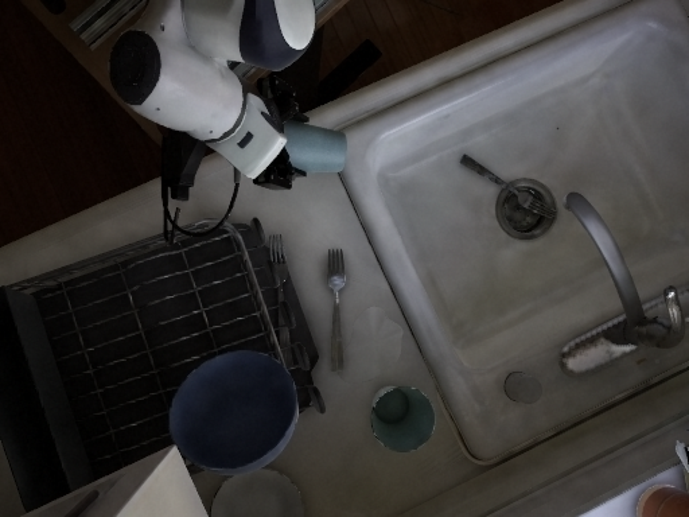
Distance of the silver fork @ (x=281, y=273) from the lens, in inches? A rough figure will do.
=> 41
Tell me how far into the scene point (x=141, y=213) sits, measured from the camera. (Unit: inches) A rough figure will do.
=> 42
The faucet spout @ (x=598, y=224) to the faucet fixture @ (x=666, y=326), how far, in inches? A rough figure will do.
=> 7
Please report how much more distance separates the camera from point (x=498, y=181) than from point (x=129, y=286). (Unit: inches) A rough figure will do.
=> 10
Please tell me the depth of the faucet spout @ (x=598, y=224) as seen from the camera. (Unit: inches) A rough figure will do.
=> 37
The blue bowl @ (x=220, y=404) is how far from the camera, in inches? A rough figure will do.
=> 38
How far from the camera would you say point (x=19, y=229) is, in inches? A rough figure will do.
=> 76
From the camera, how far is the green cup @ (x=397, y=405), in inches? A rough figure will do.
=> 42
